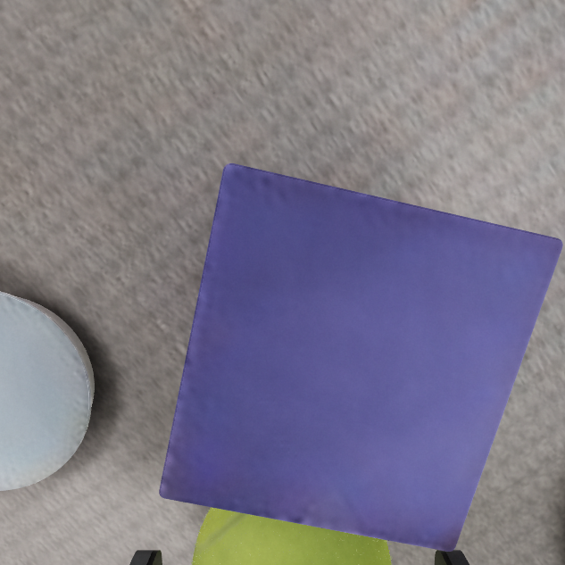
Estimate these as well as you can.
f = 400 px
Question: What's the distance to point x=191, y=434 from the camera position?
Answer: about 3.3 in

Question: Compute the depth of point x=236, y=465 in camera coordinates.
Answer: about 3.4 in

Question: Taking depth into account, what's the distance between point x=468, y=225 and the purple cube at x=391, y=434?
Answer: about 1.8 in

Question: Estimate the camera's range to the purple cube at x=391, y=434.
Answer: about 3.3 in

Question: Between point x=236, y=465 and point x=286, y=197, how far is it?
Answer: about 2.3 in

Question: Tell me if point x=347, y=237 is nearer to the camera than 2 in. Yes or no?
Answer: no

